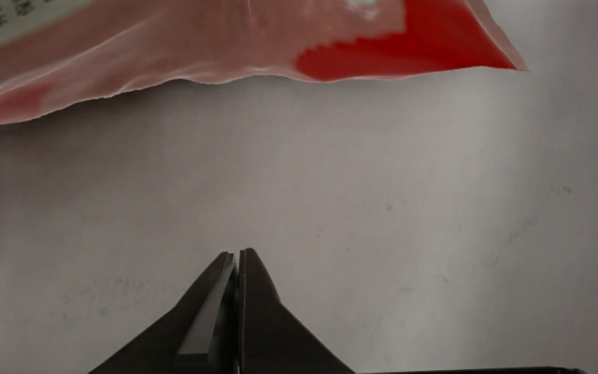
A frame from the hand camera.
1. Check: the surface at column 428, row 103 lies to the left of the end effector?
no
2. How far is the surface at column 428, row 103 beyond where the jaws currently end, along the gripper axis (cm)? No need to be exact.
8 cm or so.
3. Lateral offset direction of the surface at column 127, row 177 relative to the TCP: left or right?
Confirmed: left.
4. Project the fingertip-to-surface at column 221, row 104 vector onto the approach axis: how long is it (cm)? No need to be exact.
The surface at column 221, row 104: 8 cm.
